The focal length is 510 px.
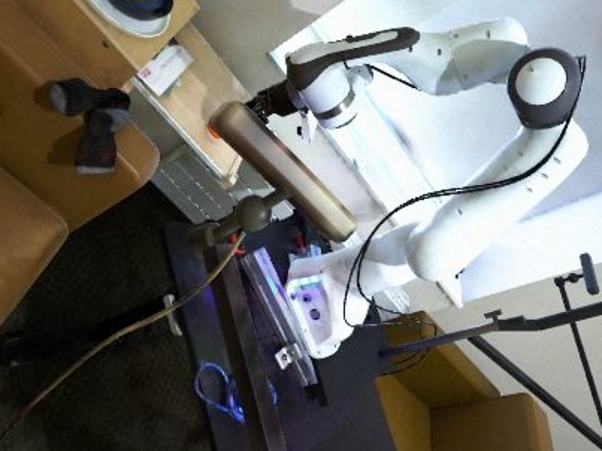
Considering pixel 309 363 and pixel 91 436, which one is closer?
pixel 309 363

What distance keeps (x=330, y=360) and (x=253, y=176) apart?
29.12 inches

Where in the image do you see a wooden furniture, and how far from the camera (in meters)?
[208, 96], 1.305 meters

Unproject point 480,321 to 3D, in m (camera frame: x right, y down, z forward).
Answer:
(0.738, 0.395, 2.127)

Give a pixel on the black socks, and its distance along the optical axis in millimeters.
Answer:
(70, 99), 910 millimeters

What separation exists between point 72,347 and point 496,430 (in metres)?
1.584

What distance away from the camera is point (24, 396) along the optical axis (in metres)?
1.355

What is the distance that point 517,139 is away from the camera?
0.859 metres

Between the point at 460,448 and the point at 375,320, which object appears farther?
the point at 460,448

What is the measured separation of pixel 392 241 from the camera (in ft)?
3.353

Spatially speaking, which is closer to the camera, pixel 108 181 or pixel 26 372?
pixel 108 181

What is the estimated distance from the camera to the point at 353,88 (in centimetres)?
101.1

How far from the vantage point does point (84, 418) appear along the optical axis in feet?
4.799

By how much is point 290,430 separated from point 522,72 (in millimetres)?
779

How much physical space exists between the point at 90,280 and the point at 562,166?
138.1cm

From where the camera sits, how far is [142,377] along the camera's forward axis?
1661 millimetres

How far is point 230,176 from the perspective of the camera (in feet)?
4.030

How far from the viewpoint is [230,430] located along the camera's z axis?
0.928m

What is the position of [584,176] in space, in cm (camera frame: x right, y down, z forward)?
(110.0, -19.0, 199.2)
